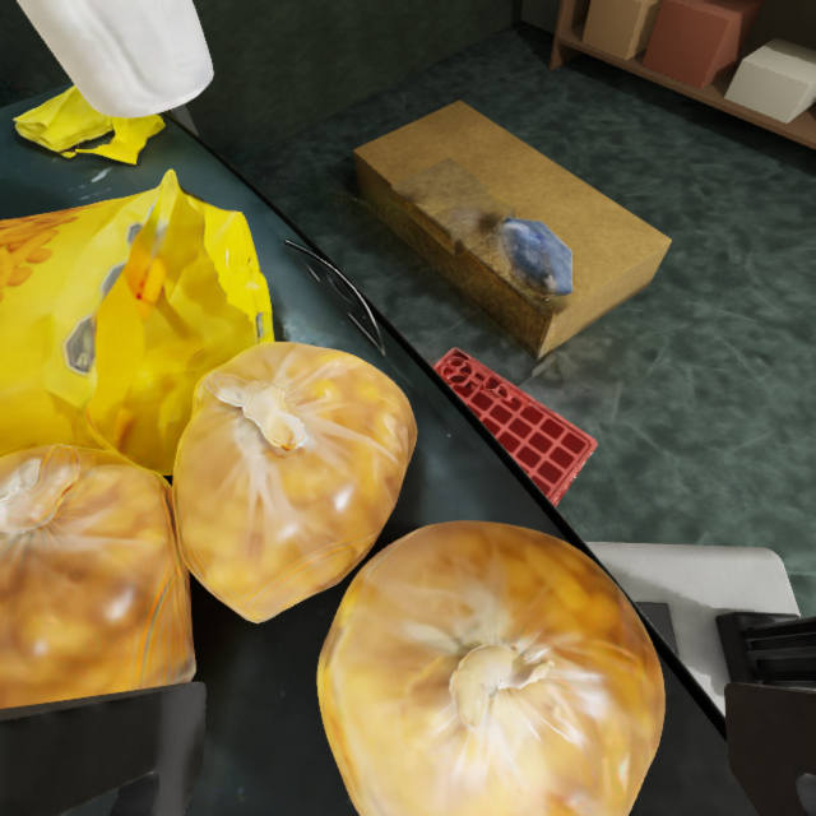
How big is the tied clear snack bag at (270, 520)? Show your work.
Actual size ≈ 15.0 cm
Endpoints: (240, 615), (327, 348)
Apparent size = √((327 − 240)² + (615 − 348)²) = 281 px
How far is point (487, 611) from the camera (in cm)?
19.1
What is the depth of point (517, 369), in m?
1.601
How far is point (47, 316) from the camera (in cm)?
27.1
